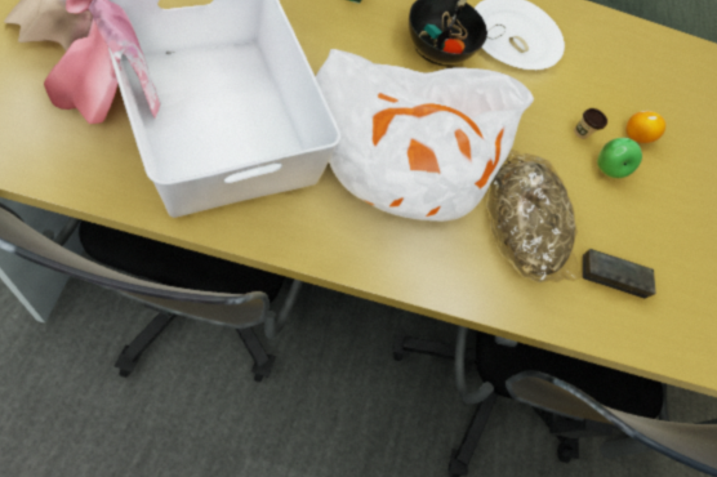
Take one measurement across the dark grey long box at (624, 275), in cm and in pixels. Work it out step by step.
Physical size ≈ 13.2 cm
Edges: (583, 262), (654, 285)
Size in pixels = sqrt((654 - 583)^2 + (285 - 262)^2) = 75 px
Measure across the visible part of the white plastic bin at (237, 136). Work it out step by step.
Physical size ≈ 29.2 cm
Edges: (126, 111), (306, 59)
Size in pixels = sqrt((306 - 126)^2 + (111 - 59)^2) = 187 px
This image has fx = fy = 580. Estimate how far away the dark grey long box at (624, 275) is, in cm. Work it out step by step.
Depth = focal length * physical size / size in pixels = 580 * 13.2 / 75 = 102.1 cm
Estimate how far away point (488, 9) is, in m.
1.348
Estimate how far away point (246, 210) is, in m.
0.971
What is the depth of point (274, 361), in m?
1.633
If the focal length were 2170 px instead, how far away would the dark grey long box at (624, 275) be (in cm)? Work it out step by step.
Depth = focal length * physical size / size in pixels = 2170 * 13.2 / 75 = 381.9 cm
